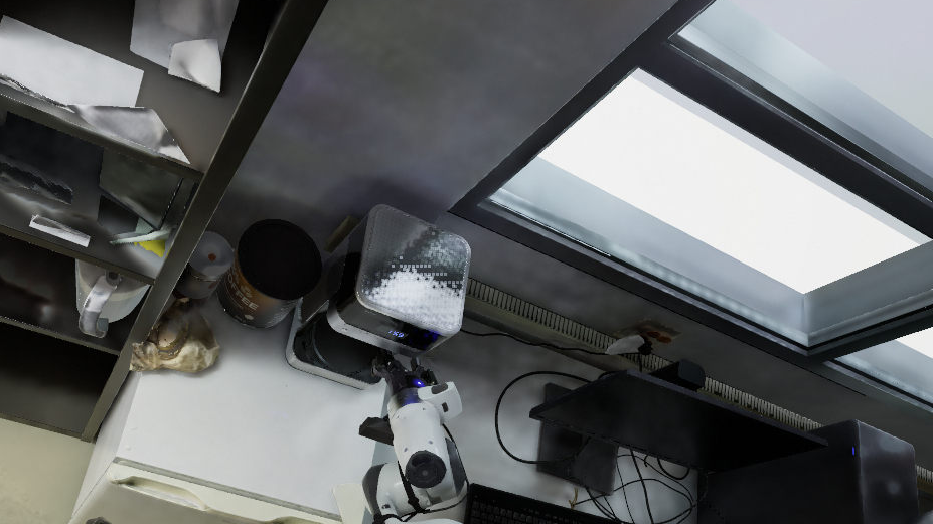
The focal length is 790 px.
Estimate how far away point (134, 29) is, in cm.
95.6
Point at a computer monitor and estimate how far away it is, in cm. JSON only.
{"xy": [671, 416], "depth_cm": 167.3}
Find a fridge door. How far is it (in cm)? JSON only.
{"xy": [236, 520], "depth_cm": 149.6}
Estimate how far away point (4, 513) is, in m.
2.027
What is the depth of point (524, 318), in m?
1.903
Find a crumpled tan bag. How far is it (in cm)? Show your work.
Location: (180, 350)
Opposite edges: (174, 370), (176, 298)
Size in pixels = √((176 − 174)² + (370 − 298)²) = 72 px
True size ≈ 13.3 cm
Distance = focal length × true size / size in pixels = 790 × 13.3 / 72 = 145.9 cm
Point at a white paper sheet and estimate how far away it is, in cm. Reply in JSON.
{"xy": [68, 72], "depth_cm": 90.3}
